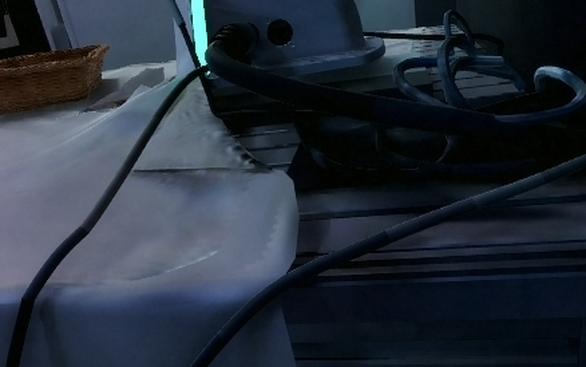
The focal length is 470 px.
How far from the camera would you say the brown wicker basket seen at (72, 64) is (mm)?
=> 666mm from the camera.
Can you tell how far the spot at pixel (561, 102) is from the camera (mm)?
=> It's roughly 354mm from the lens.
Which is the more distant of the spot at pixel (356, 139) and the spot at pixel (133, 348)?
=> Farther: the spot at pixel (356, 139)
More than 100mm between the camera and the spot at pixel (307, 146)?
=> Yes
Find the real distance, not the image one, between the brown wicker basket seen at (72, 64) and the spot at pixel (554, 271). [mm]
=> Approximately 662mm.
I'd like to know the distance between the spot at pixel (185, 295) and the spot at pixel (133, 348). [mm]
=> 41mm
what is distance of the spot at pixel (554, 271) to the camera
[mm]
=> Roughly 189mm from the viewpoint.
